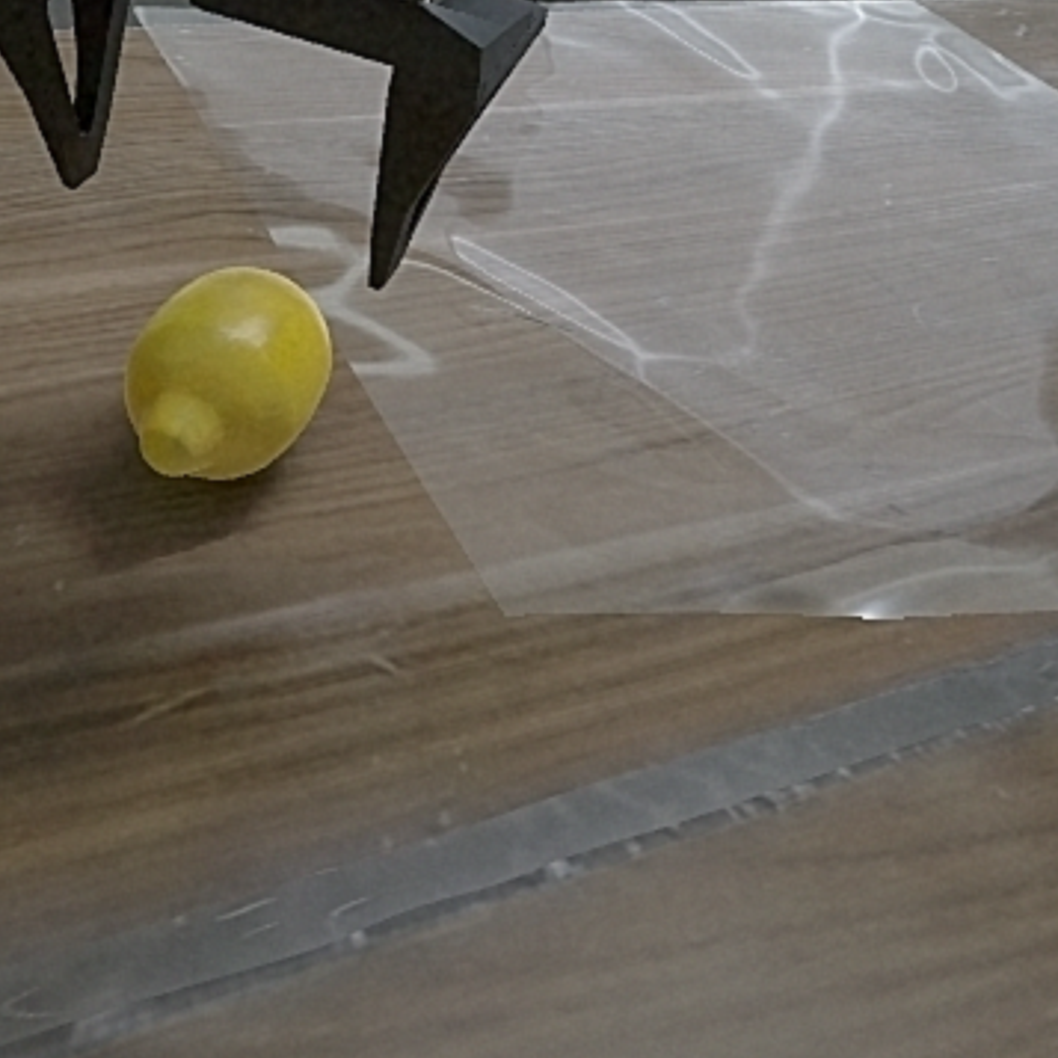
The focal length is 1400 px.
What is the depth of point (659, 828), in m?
0.343
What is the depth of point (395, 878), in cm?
32.2
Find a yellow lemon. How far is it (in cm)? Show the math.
Position in the image: (208, 392)
Edge pixels: (160, 311), (290, 441)
Size in the image = sqrt((290 - 160)^2 + (441 - 311)^2) = 184 px
Real size: about 5.3 cm
Depth = focal length * real size / size in the image = 1400 * 5.3 / 184 = 40.3 cm
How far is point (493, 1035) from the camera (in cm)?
29.5
